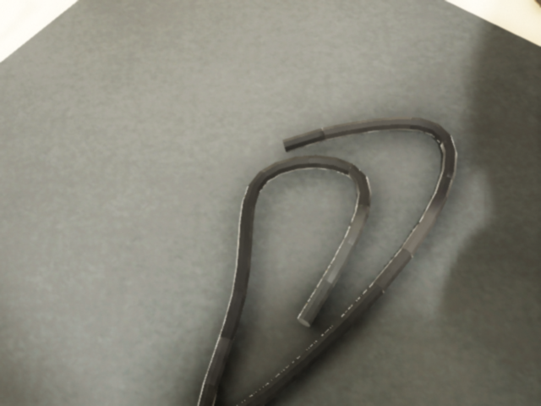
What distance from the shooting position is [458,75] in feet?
0.95

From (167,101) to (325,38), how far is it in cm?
6.5

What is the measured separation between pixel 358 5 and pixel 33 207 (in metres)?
0.15

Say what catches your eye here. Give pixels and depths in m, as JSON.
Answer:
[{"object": "cables", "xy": [396, 268], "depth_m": 0.246}]

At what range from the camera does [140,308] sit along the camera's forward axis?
25.3cm

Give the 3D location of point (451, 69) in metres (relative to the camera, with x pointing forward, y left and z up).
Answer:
(0.291, -0.066, 0.049)

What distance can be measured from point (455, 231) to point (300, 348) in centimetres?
6.3

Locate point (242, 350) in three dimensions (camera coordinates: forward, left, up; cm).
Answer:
(24.2, 0.9, -4.5)

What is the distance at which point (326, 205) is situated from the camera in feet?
0.87

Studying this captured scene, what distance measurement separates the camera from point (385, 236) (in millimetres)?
257

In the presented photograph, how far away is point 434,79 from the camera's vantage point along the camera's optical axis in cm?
29.0

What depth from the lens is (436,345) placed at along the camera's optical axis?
23.6cm

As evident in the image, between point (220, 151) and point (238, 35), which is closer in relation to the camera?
point (220, 151)

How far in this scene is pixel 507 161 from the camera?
0.27m

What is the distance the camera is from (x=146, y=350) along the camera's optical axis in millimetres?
245

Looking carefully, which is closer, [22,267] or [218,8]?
[22,267]

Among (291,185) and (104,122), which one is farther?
(104,122)

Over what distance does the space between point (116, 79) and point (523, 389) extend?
0.604ft
